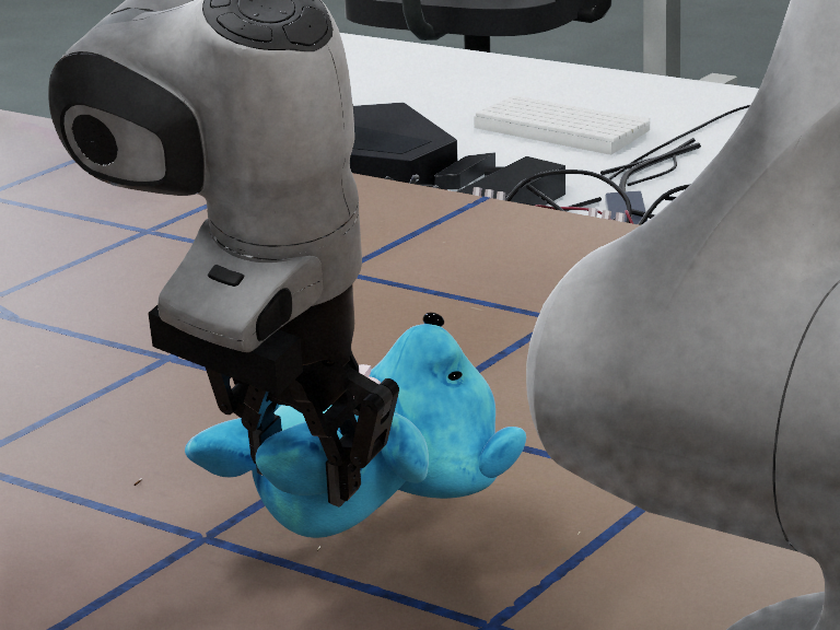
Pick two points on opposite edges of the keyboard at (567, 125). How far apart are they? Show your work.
Real size ~ 20.8 cm
Edges: (479, 111), (638, 137)
Size in the image = sqrt((638 - 479)**2 + (137 - 111)**2) = 161 px
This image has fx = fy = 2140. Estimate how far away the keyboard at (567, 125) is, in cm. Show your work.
Distance = focal length * real size / size in the image = 2140 * 20.8 / 161 = 276.5 cm
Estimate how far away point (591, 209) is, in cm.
218.9
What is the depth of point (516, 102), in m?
2.726
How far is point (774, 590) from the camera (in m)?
1.410
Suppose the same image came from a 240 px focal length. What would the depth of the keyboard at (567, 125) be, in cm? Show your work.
Distance = focal length * real size / size in the image = 240 * 20.8 / 161 = 31.0 cm
